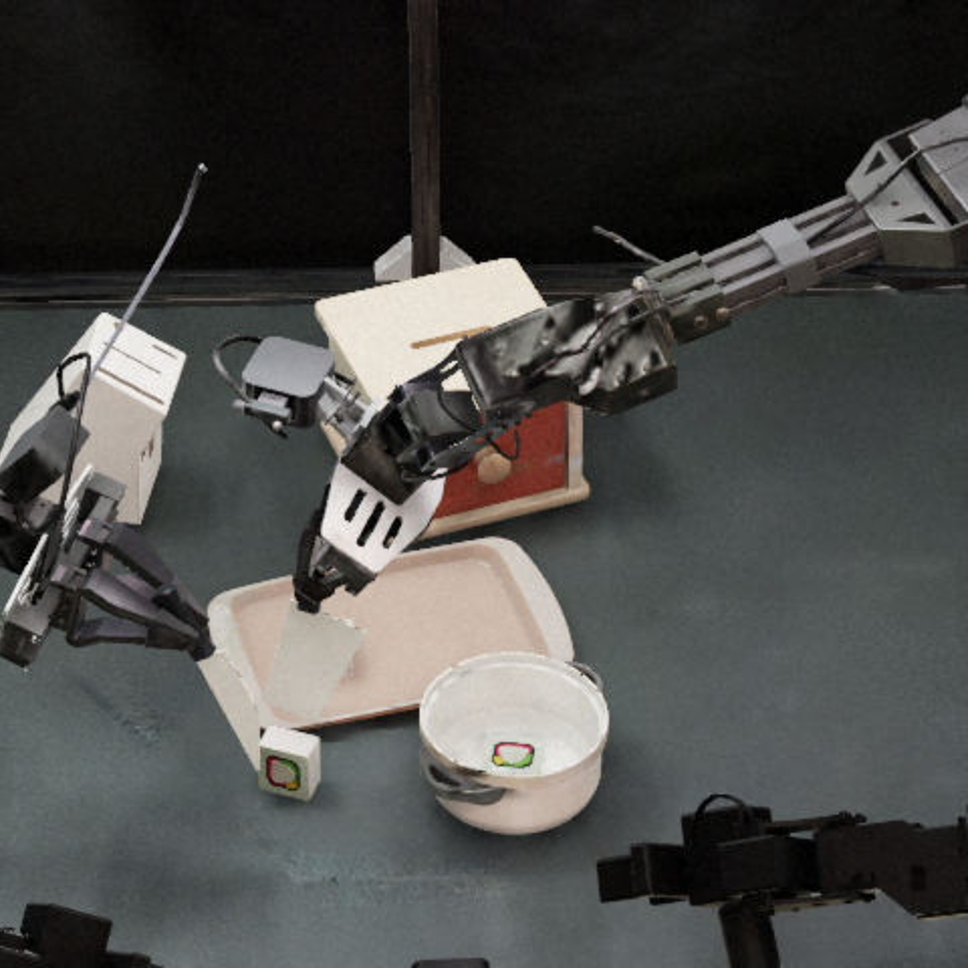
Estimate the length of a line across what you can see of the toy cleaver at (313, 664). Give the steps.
True size ≈ 4.5 cm
Edge pixels: (278, 645), (340, 680)
Size in pixels = √((340 − 278)² + (680 − 645)²) = 71 px
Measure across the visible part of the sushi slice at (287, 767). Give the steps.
True size ≈ 4.3 cm
Edge pixels: (281, 794), (297, 732)
Size in pixels = √((297 − 281)² + (794 − 732)²) = 64 px
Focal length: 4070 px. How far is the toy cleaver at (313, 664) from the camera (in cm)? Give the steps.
Distance = focal length × true size / size in pixels = 4070 × 4.5 / 71 = 258.0 cm
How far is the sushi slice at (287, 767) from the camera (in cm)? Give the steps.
Distance = focal length × true size / size in pixels = 4070 × 4.3 / 64 = 273.5 cm
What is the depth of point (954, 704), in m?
2.66
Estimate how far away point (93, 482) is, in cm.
253.5
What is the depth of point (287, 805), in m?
2.60
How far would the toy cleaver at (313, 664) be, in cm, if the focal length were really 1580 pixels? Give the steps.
Distance = focal length × true size / size in pixels = 1580 × 4.5 / 71 = 100.1 cm
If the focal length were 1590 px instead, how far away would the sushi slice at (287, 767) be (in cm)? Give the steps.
Distance = focal length × true size / size in pixels = 1590 × 4.3 / 64 = 106.8 cm
